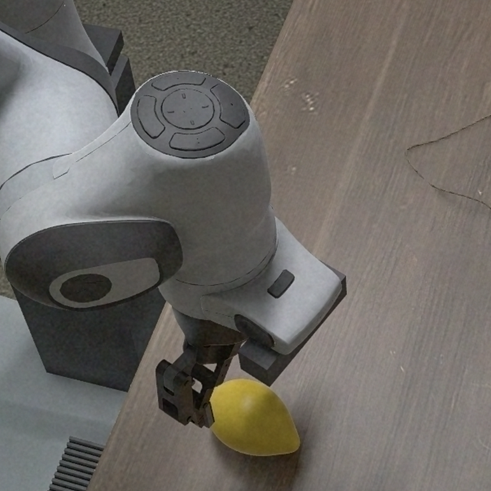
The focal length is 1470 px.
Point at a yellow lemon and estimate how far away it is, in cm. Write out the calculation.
Location: (265, 429)
Endpoints: (252, 380), (256, 455)
Apparent size = √((256 − 252)² + (455 − 380)²) = 75 px
True size ≈ 6.3 cm
Distance from the camera = focal length × true size / apparent size = 1470 × 6.3 / 75 = 123.5 cm
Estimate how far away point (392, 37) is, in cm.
146.3
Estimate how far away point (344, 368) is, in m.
1.282
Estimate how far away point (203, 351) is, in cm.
106.0
